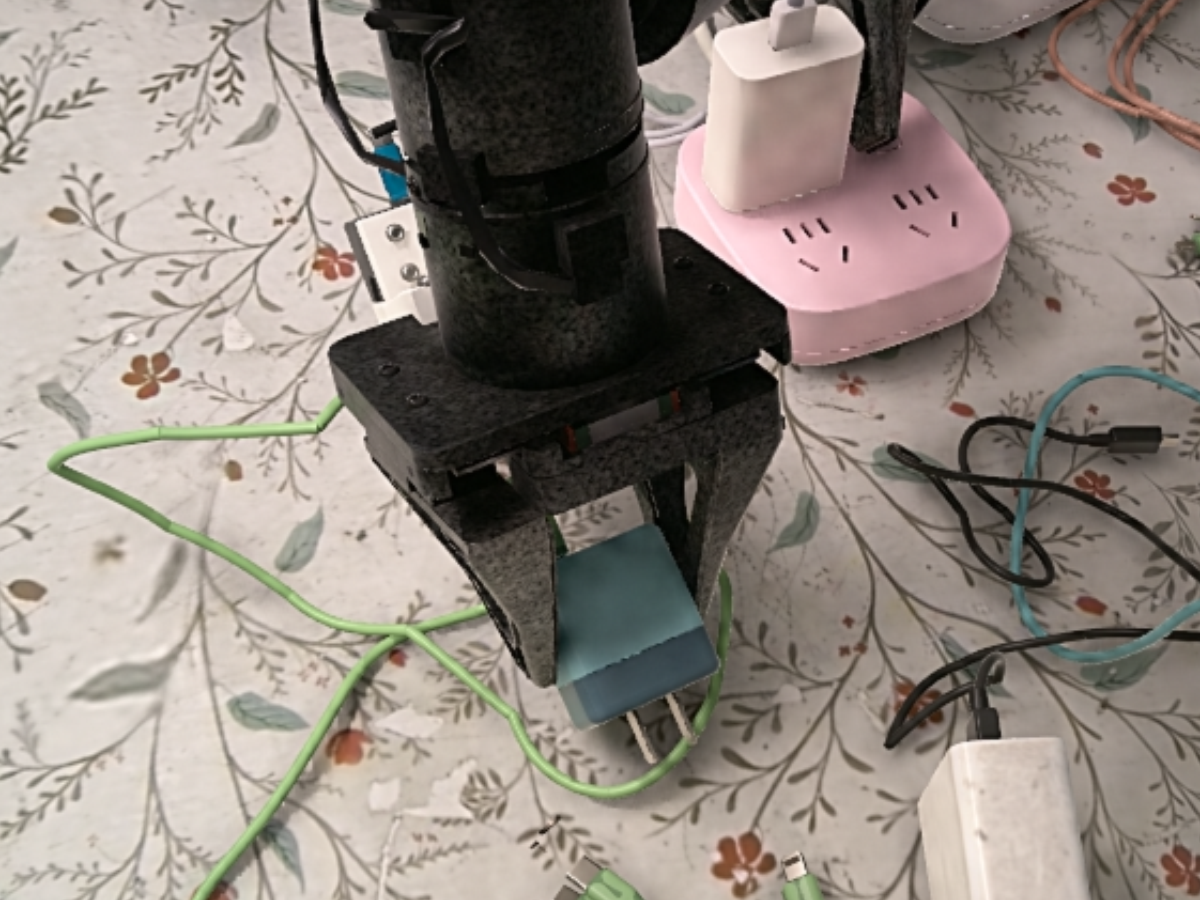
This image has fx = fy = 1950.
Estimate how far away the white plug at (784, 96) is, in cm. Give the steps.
True size ≈ 4.8 cm
Opposite edges: (710, 90), (855, 103)
Apparent size = √((855 - 710)² + (103 - 90)²) = 146 px
Distance = focal length × true size / apparent size = 1950 × 4.8 / 146 = 64.1 cm
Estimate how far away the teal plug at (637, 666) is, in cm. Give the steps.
True size ≈ 6.3 cm
Opposite edges: (627, 530), (644, 756)
Apparent size = √((644 - 627)² + (756 - 530)²) = 227 px
Distance = focal length × true size / apparent size = 1950 × 6.3 / 227 = 54.1 cm
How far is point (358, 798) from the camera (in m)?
0.55
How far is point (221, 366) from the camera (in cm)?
63.0
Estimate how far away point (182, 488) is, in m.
0.60
